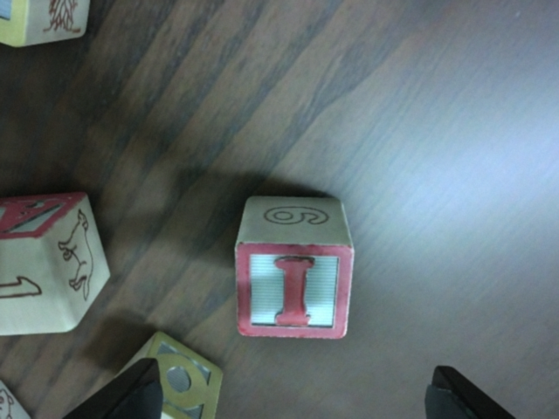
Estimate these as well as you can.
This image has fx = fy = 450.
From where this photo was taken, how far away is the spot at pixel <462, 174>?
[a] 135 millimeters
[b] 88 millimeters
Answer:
a
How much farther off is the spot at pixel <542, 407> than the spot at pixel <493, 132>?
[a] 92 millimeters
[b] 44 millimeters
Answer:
b
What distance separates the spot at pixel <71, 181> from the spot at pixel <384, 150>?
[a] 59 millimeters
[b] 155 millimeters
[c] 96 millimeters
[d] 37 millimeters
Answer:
c
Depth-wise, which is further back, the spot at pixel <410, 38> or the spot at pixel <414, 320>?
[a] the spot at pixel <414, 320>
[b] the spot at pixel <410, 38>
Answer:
a
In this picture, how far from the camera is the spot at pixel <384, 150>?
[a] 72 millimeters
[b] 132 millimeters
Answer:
b
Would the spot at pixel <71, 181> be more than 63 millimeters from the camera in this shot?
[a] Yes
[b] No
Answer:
a
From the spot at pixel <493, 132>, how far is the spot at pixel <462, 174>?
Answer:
15 millimeters
